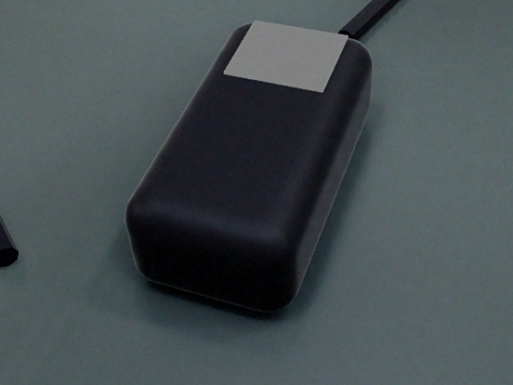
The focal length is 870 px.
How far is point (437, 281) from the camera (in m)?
0.220
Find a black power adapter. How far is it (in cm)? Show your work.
Position in the image: (280, 181)
Opposite edges: (173, 128), (337, 193)
Size in the image = √((337 − 173)² + (193 − 128)²) = 176 px
True size ≈ 4.6 cm
Depth = focal length × true size / size in the image = 870 × 4.6 / 176 = 22.7 cm
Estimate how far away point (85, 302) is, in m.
0.225
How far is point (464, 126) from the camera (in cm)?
26.1
